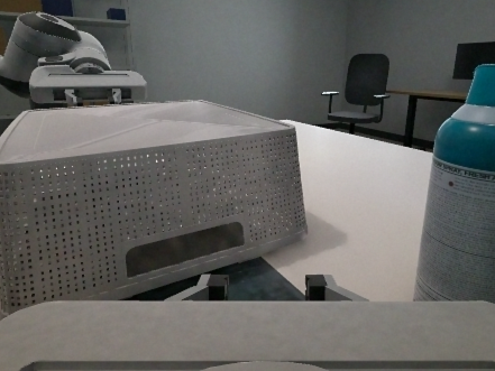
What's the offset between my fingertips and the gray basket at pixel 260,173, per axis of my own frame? Left: 0.6 cm / up: 4.7 cm / forward: 15.0 cm.
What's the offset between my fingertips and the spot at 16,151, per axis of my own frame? Left: 20.0 cm / up: 7.2 cm / forward: 8.1 cm.
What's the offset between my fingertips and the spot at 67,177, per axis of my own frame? Left: 14.8 cm / up: 5.4 cm / forward: 6.2 cm.
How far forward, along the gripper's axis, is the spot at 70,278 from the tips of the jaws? 6.9 cm.
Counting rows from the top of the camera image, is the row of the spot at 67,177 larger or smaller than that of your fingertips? Smaller.
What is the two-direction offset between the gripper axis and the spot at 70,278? Left: 15.3 cm / down: 2.6 cm.
